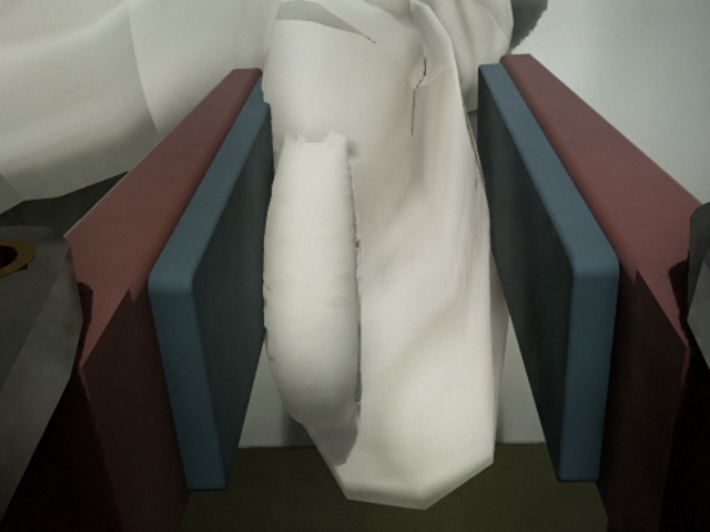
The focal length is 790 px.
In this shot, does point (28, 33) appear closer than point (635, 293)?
No

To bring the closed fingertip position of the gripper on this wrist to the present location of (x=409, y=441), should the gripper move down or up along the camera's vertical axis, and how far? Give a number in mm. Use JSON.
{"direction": "down", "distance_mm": 38}

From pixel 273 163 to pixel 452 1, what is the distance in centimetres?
6.3

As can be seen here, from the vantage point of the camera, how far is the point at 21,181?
0.452 feet

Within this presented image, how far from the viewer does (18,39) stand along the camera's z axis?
12.9 centimetres

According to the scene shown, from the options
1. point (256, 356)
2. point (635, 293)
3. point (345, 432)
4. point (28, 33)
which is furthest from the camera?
point (28, 33)

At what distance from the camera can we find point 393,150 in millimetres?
98

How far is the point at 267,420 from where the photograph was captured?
17.0cm

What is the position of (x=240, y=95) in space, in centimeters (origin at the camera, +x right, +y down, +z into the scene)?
(-1.4, -2.0, 9.4)

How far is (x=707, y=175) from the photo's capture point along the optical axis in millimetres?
171

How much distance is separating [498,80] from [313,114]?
0.023 metres

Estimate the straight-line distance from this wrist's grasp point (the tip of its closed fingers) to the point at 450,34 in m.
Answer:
0.040

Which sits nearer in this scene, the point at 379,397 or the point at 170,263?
the point at 170,263

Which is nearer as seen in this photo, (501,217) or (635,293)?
(635,293)

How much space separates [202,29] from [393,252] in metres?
0.062

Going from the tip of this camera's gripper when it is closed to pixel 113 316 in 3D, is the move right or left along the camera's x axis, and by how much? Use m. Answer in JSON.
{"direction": "left", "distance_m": 0.018}

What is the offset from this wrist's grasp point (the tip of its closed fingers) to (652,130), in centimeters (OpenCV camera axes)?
(6.1, -1.2, 6.4)

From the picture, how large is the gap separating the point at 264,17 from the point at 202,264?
0.090 meters

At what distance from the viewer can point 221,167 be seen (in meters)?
0.074

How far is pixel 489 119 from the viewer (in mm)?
95

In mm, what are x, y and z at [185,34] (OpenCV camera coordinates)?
(-29, -39, 135)

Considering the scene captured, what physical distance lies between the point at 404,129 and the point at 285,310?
0.105 feet

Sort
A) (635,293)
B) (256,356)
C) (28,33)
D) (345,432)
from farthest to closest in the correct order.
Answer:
(28,33) > (345,432) > (256,356) > (635,293)

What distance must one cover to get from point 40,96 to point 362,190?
2.58 inches

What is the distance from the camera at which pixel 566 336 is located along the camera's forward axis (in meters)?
0.056

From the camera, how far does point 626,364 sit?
52 millimetres

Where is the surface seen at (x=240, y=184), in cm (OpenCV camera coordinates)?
(-1.1, -0.7, 7.3)
